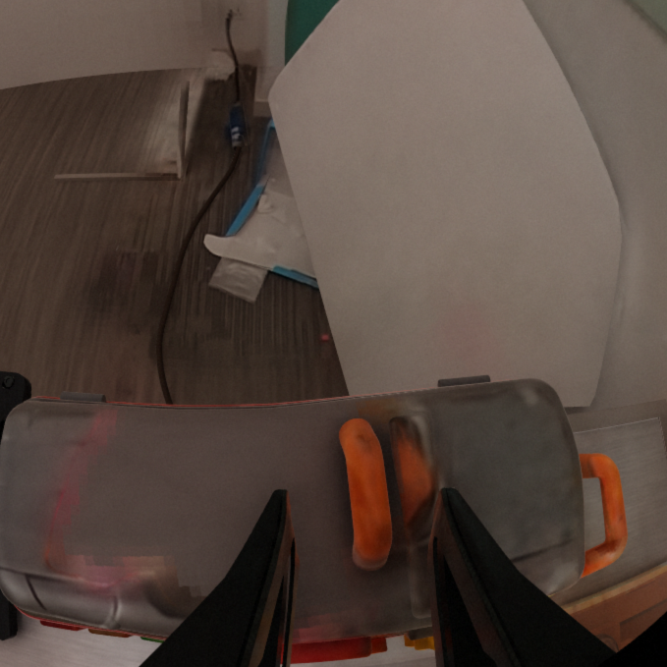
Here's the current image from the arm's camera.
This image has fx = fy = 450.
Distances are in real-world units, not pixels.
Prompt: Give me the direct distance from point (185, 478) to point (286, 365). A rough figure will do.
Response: Measured point to point, point (185, 478) and point (286, 365) are 35 inches apart.

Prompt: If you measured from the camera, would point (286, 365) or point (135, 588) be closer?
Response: In this photo, of point (286, 365) and point (135, 588), the one closer to the camera is point (135, 588).

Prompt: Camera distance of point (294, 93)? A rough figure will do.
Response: From the viewpoint of this photo, point (294, 93) is 39 inches away.

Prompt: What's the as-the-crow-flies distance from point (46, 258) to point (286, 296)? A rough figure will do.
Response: The Euclidean distance from point (46, 258) to point (286, 296) measures 28 inches.

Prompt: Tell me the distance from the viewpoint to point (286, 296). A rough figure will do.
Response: Seen from the camera, point (286, 296) lies at a depth of 44 inches.

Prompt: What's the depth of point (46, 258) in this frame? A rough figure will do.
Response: The z-distance from the camera to point (46, 258) is 43 inches.

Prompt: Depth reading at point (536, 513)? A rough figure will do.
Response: Point (536, 513) lies at roughly 6 inches from the camera.

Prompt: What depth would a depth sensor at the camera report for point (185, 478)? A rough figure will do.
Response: From the viewpoint of this photo, point (185, 478) is 6 inches away.

